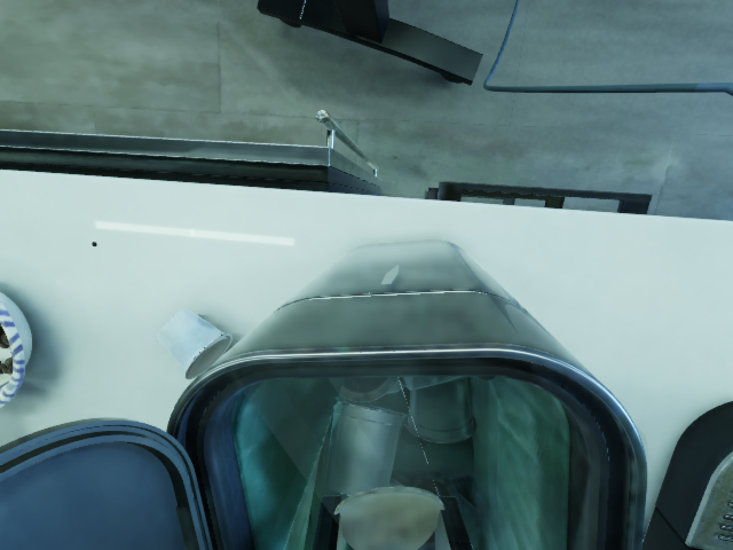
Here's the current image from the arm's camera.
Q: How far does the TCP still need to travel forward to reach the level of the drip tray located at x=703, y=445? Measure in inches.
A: 5.5 in.
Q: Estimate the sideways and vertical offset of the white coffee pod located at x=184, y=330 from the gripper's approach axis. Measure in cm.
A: Left: 16.0 cm, up: 1.8 cm.
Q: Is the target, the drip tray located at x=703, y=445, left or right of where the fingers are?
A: Right.
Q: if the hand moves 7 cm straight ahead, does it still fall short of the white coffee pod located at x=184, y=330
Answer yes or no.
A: Yes.
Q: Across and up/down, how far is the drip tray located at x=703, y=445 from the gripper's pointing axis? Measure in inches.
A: Right: 10.2 in, down: 2.6 in.
